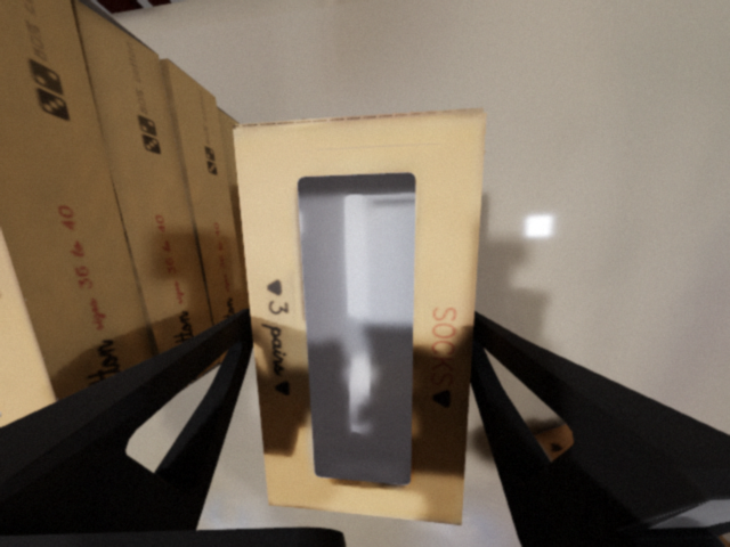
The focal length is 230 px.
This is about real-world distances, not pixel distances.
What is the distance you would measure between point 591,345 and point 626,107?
0.213 metres

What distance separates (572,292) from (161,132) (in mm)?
334

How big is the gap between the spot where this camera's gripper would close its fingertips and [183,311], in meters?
0.096

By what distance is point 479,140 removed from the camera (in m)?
0.082

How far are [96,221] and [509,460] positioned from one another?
0.588 feet

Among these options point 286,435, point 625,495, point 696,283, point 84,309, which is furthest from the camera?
point 696,283

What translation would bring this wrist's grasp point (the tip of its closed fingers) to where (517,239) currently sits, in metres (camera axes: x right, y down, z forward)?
(0.148, -0.053, 0.105)

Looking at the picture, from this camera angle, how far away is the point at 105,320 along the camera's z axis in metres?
0.091

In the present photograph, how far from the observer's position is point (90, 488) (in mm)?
46

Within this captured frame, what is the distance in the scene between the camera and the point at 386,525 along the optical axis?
281mm

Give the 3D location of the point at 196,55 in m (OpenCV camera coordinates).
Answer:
(-0.163, -0.212, 0.222)

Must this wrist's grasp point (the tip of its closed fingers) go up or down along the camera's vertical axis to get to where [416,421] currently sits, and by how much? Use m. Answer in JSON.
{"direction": "down", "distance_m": 0.044}

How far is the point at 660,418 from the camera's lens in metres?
0.046

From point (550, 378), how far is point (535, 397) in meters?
0.240

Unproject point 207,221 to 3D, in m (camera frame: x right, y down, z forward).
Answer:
(-0.099, -0.033, 0.144)

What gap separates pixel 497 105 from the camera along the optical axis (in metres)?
0.201

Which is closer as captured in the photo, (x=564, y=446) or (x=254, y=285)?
(x=254, y=285)

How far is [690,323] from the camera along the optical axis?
211 millimetres

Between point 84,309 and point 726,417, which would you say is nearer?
point 84,309

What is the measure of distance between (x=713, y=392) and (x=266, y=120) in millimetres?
504

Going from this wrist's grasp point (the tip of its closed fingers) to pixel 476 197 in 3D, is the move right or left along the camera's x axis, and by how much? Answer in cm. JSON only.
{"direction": "right", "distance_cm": 4.5}

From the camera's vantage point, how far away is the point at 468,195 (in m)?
0.085

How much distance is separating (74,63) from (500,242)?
0.916 feet

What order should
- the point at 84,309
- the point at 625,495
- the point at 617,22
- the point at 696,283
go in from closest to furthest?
the point at 625,495
the point at 84,309
the point at 617,22
the point at 696,283

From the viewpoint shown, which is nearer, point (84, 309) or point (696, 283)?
point (84, 309)

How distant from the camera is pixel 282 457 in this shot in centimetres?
11.1

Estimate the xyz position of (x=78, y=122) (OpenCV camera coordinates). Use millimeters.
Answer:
(-111, -58, 88)
